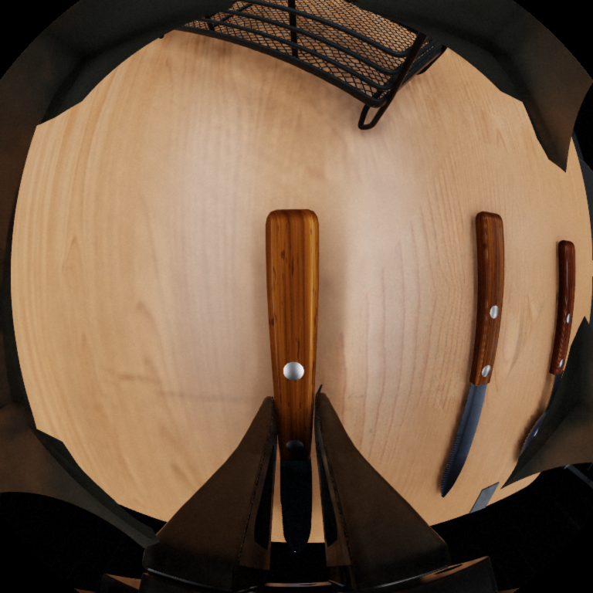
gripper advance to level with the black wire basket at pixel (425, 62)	6 cm
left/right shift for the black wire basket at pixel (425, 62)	6 cm to the right
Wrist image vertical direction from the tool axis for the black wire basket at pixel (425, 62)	up
